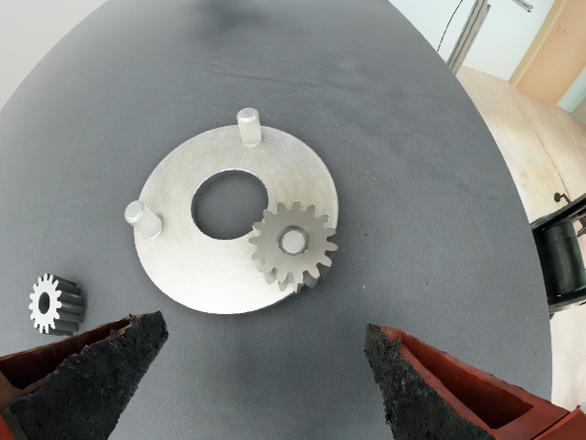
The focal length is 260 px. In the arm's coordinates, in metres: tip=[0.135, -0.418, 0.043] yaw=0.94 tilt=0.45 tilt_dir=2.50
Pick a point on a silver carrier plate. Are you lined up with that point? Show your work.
Silver carrier plate: at (168, 190)
Where the gripper would land: (275, 339)
Gap right in the image ≈ -0.076 m
Gap up in the image ≈ 0.092 m
Image right, in the arm's axes = (cos(yaw), sin(yaw)) = (cos(0.94), sin(0.94)) = (0.590, 0.808)
Image up, in the arm's axes = (-sin(yaw), cos(yaw)) = (-0.808, 0.590)
Move = gap right * image right + gap up * image up = -0.076 * (0.590, 0.808) + 0.092 * (-0.808, 0.590) = (-0.119, -0.007) m
New position = tip + move = (0.135, -0.418) + (-0.119, -0.007) = (0.016, -0.425) m
Distance to move = sqrt((-0.119)^2 + (-0.007)^2) = 0.119 m
Lined up (within 0.02 m)? 0.119 >= 0.02, so no
